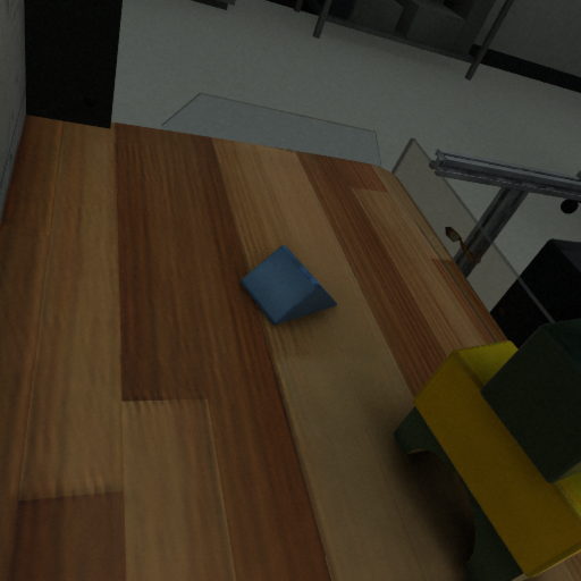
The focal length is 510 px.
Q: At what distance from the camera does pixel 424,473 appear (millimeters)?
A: It's roughly 192 millimeters from the lens.
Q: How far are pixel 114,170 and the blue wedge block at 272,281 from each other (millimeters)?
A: The distance is about 112 millimeters.
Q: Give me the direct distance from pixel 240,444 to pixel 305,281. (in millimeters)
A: That's roughly 78 millimeters.
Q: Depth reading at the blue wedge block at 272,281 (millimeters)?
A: Its depth is about 229 millimeters.
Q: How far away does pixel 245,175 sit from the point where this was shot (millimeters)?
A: I'd say 310 millimeters.
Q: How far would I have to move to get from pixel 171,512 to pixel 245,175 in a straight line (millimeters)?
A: Estimated: 208 millimeters.
